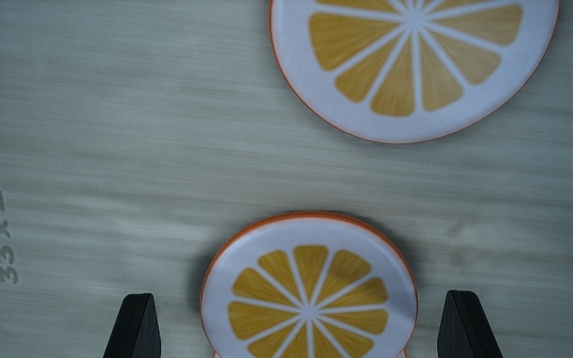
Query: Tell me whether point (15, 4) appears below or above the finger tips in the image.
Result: Above
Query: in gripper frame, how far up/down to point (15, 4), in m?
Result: Up: 0.071 m
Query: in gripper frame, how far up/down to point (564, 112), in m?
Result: Up: 0.048 m
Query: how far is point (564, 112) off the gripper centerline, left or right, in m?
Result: Right: 0.058 m
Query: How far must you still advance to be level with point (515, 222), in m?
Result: 0.006 m
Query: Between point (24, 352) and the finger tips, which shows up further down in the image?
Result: Point (24, 352)
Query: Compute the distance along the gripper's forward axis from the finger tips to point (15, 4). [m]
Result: 0.008 m
